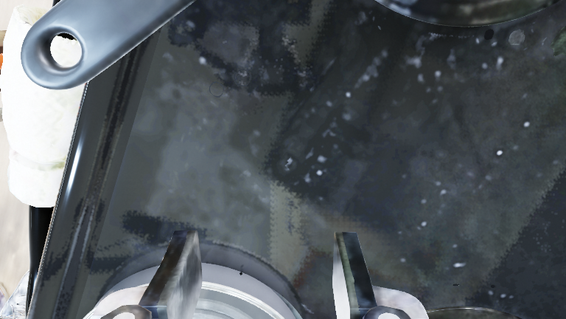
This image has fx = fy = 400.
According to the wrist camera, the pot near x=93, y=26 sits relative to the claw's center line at 70 millimeters up.
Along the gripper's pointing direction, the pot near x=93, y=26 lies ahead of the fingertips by 52 millimeters.
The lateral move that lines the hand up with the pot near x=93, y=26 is 69 millimeters to the left.
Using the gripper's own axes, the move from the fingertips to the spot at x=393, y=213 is 93 millimeters to the right, 73 millimeters down and 168 millimeters forward.
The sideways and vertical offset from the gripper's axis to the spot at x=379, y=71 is 73 millimeters to the right and 37 millimeters up.
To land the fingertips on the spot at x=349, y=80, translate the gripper 53 millimeters to the right, 31 millimeters up and 168 millimeters forward.
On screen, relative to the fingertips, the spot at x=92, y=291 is lower.
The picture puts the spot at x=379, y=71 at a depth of 280 millimeters.
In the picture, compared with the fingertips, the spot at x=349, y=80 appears higher.
